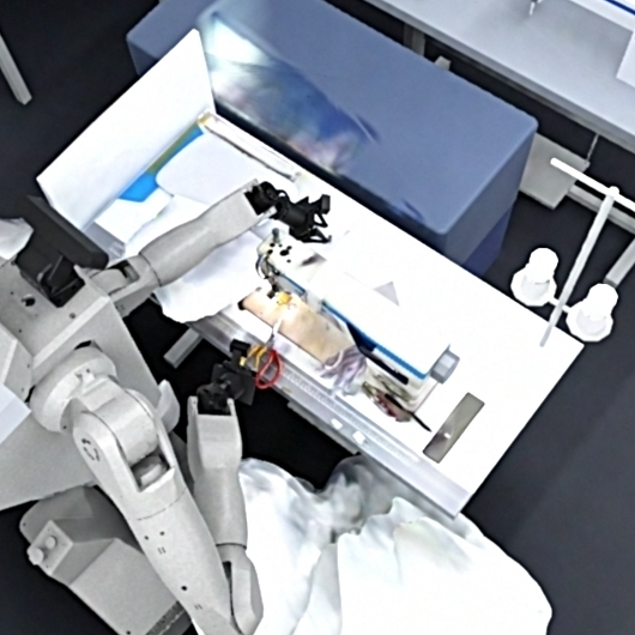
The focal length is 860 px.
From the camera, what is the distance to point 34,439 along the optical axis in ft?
4.768

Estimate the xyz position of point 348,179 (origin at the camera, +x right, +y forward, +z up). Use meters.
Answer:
(0.082, 2.371, 0.371)

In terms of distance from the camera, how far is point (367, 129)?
2.427 meters

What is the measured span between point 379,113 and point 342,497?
1.068 metres

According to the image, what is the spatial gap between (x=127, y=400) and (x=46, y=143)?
226.8 centimetres

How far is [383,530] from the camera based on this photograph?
1993mm

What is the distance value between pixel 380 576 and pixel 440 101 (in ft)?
4.312

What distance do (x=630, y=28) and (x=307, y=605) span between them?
66.21 inches

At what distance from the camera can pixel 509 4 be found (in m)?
2.567

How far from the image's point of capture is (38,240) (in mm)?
1327

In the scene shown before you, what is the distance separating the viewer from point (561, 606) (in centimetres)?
249.6

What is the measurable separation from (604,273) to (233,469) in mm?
1803

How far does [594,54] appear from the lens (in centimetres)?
246.9

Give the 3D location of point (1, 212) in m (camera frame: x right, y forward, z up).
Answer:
(-1.176, 3.220, 0.387)

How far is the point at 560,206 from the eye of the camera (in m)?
3.126

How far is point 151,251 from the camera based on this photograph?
192.7 cm

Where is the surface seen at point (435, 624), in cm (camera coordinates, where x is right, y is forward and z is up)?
(27.5, 196.4, -71.5)

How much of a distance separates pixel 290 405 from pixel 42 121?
5.189ft
